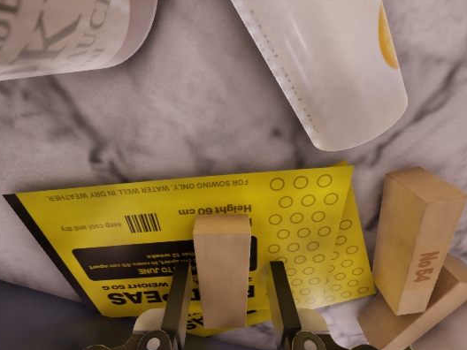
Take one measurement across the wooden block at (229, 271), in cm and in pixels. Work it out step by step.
True size ≈ 2.5 cm
Endpoints: (197, 271), (249, 271)
Size in the image = 249 − 197 = 52 px
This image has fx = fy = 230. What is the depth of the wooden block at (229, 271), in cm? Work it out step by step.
Depth = focal length × true size ÷ size in the image = 230 × 2.5 ÷ 52 = 11.1 cm
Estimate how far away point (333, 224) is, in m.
0.114
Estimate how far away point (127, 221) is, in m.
0.111
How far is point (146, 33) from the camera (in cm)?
6.9
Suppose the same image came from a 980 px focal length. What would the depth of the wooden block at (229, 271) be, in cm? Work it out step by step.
Depth = focal length × true size ÷ size in the image = 980 × 2.5 ÷ 52 = 47.1 cm
